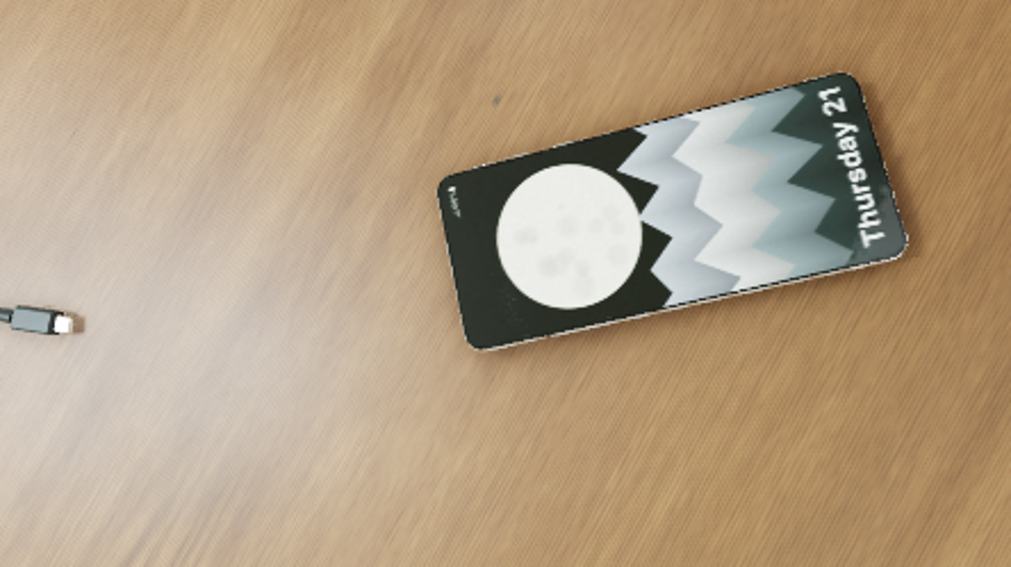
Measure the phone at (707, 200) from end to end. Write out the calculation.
Real size: about 16.4 cm
Endpoints: (448, 259), (882, 162)
Apparent size = sqrt((882 - 448)^2 + (259 - 162)^2) = 445 px
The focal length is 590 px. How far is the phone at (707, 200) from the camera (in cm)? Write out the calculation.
Distance = focal length * real size / apparent size = 590 * 16.4 / 445 = 21.7 cm
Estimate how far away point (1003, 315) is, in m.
0.206
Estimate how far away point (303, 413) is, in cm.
24.1
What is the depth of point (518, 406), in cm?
22.8
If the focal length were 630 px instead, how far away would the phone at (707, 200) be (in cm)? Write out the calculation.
Distance = focal length * real size / apparent size = 630 * 16.4 / 445 = 23.2 cm
